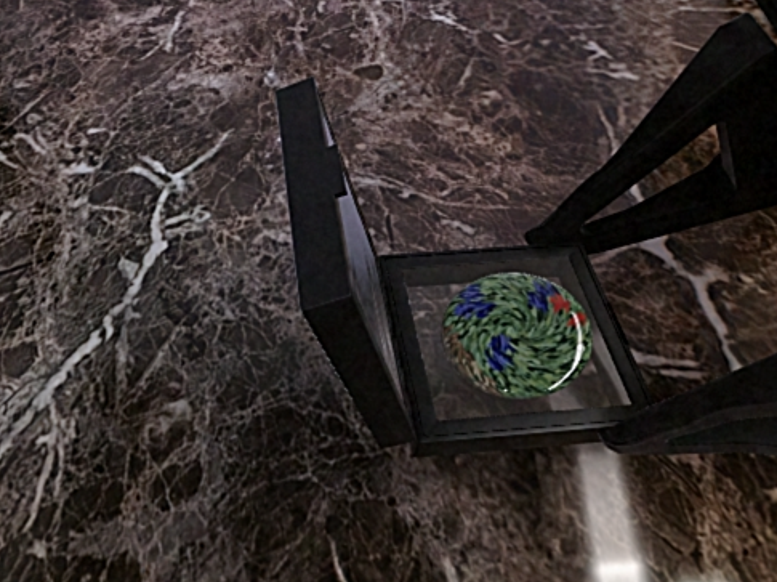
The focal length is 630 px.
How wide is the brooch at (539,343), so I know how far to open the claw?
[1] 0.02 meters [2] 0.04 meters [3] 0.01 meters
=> 2
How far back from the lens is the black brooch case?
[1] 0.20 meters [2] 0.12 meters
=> 2
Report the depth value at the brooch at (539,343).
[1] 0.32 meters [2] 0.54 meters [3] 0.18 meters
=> 3
